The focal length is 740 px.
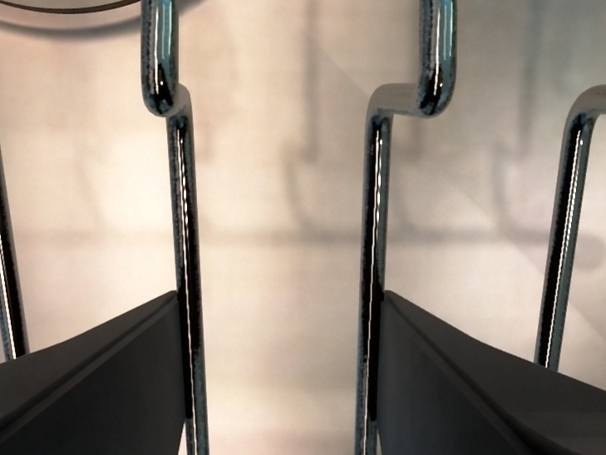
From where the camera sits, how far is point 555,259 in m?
0.100

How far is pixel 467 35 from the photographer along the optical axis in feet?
0.591

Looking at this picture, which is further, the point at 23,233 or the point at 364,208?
the point at 23,233

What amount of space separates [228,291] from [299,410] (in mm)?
41

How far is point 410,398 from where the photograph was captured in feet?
0.266

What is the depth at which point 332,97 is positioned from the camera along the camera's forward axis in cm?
18.6

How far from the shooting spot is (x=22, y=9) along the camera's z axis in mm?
182

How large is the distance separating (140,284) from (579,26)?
5.07 inches

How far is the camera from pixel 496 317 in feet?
0.669

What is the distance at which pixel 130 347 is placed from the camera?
0.077m

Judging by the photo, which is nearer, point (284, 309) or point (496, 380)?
point (496, 380)

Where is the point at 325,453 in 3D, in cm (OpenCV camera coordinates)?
(0.6, 6.4, 21.2)

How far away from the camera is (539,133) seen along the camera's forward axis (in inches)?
7.38

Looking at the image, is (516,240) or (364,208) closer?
(364,208)

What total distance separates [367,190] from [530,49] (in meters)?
0.103

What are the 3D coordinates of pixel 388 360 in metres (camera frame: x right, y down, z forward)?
(0.011, 0.017, 0.095)

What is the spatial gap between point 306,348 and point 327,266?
0.025m

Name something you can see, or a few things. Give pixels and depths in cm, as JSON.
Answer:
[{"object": "wire plate stand", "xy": [419, 97], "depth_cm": 6.8}]
